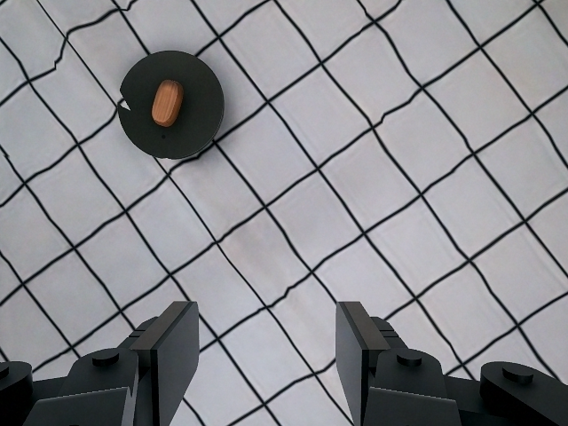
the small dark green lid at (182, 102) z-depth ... 21.1cm
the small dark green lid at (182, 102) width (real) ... 6.0cm
